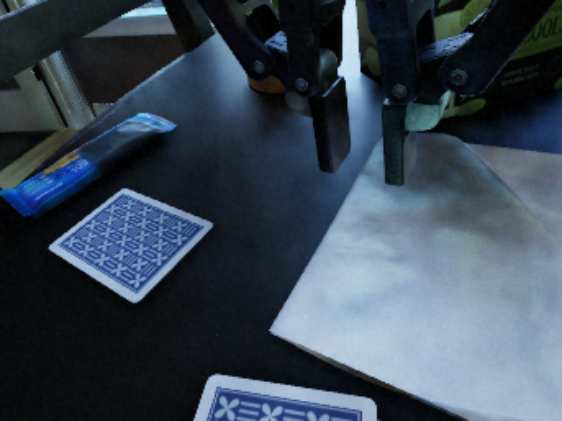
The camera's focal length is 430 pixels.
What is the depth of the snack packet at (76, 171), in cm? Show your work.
Actual size ≈ 13.2 cm
Edge pixels: (13, 207), (167, 121)
Size in the image = sqrt((167 - 13)^2 + (207 - 121)^2) = 176 px
Depth = focal length * actual size / size in the image = 430 * 13.2 / 176 = 32.2 cm
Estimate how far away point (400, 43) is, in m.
0.134
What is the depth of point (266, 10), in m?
0.180
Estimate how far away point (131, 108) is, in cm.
42.0
